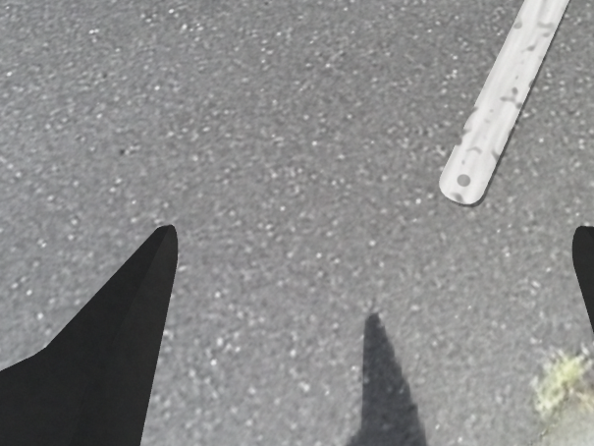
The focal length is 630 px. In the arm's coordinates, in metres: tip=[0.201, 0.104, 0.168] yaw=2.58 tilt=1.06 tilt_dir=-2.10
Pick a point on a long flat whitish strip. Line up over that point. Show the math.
Long flat whitish strip: at (515, 60)
Going straight down, the gripper lands at: (375, 323)
Error right in the picture ≈ 0.046 m
Error up in the picture ≈ 0.082 m
Picture right, in the arm's axes = (cos(yaw), sin(yaw)) = (cos(2.58), sin(2.58)) = (-0.846, 0.533)
Picture up, in the arm's axes = (-sin(yaw), cos(yaw)) = (-0.533, -0.846)
Move = error right × picture right + error up × picture up = 0.046 × (-0.846, 0.533) + 0.082 × (-0.533, -0.846) = (-0.083, -0.045) m
New position = tip + move = (0.201, 0.104) + (-0.083, -0.045) = (0.118, 0.059) m
Length of the move = √((-0.083)² + (-0.045)²) = 0.094 m
Lined up to begin with (within 0.02 m)? 0.094 ≥ 0.02, so no
